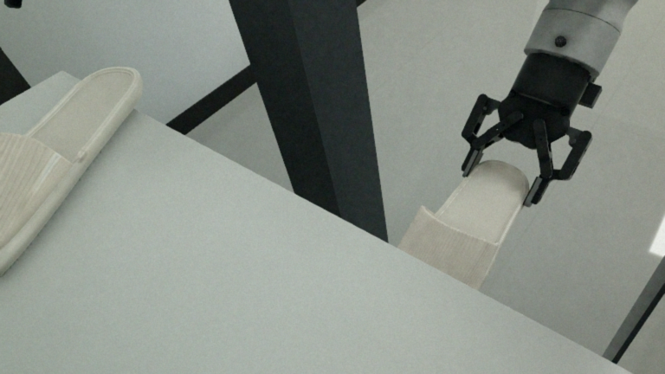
What's nearer the camera in this picture, the white slipper near x=45, y=155 or point x=328, y=116?
the white slipper near x=45, y=155
Estimate depth: point x=509, y=320.
approx. 206 millimeters
What's the distance from my viewpoint to point x=364, y=119?
approx. 874 millimeters
